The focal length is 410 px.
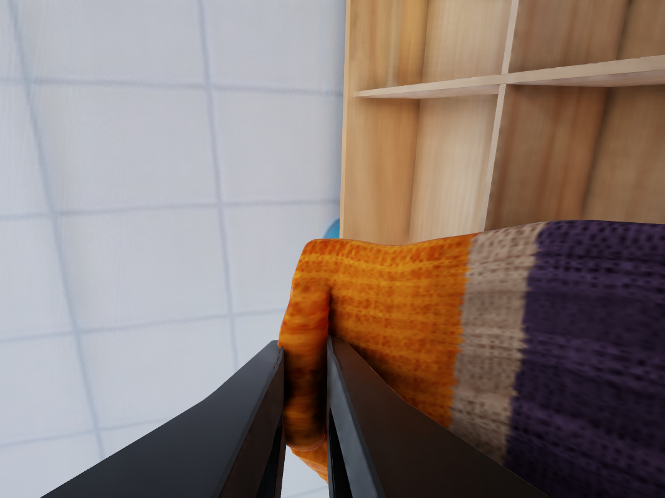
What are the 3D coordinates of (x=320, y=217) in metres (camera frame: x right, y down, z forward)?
(-0.007, -0.019, 0.241)

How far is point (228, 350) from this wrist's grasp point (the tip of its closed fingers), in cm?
16.9

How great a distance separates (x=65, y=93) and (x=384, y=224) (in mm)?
171

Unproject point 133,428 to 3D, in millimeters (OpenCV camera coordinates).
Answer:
(-118, 106, 235)

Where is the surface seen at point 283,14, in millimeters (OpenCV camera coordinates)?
(-25, -120, 207)

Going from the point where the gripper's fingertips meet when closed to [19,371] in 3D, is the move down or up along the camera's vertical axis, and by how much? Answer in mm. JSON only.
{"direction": "down", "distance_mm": 40}

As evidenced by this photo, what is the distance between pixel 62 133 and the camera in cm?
18.8

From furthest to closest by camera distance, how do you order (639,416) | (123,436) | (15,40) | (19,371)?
(123,436) → (19,371) → (15,40) → (639,416)

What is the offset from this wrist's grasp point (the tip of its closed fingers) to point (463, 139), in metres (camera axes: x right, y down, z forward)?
(0.064, -0.075, 0.099)

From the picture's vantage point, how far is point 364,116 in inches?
8.23

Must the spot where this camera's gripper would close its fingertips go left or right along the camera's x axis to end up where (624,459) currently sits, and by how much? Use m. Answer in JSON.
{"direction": "right", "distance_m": 0.041}

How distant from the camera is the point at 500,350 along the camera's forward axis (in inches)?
2.47

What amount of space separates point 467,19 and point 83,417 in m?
0.28

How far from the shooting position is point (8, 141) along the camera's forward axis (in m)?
0.18

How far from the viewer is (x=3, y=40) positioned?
0.565ft

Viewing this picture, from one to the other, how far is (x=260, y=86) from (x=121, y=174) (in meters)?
0.08

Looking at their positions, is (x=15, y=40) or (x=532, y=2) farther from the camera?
(x=15, y=40)

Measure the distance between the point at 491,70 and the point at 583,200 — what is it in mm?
67

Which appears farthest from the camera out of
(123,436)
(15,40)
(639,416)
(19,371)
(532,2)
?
(123,436)

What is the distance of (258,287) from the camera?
24.0 cm

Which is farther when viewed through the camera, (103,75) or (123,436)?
(123,436)

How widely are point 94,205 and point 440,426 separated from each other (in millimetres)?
207

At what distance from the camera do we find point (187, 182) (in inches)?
8.34

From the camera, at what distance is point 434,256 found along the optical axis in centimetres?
7.1

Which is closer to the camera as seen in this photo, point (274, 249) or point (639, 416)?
point (639, 416)

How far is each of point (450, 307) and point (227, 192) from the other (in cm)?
17.5

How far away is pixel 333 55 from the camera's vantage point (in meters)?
0.22
